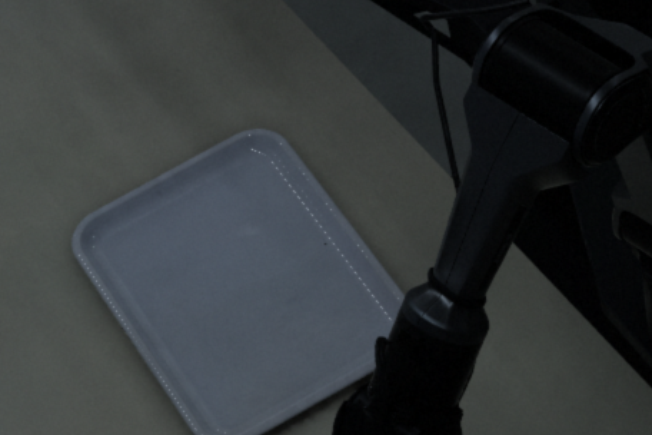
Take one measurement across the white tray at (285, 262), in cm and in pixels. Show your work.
Actual size ≈ 19.6 cm
Edge pixels: (140, 353), (344, 217)
Size in pixels = √((344 − 140)² + (353 − 217)²) = 245 px
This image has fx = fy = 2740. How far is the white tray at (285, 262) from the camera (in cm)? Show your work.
Depth = focal length × actual size / size in pixels = 2740 × 19.6 / 245 = 219.2 cm
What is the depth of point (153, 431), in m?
2.087
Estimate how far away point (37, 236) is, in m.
2.213
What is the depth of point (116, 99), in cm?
228.5
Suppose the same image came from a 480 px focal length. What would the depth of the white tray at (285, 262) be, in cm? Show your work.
Depth = focal length × actual size / size in pixels = 480 × 19.6 / 245 = 38.4 cm
